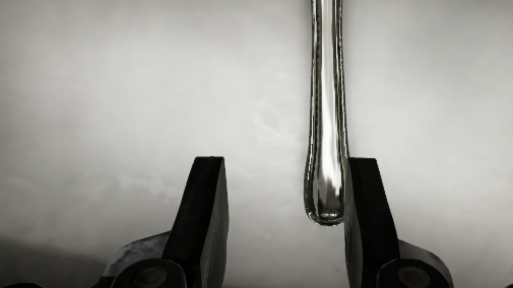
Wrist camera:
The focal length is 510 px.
1. What planar move lines the claw up with the spot at (233, 21), no forward motion? [cm] Just the number. Use signs: + is right and up.
(-2.0, +2.5)
2. How far from the tips of my gripper is the spot at (319, 227)? [cm] Just the number.
9.9
3. how far is the spot at (13, 108) away from the gripper tips
[cm] Just the number.
12.9
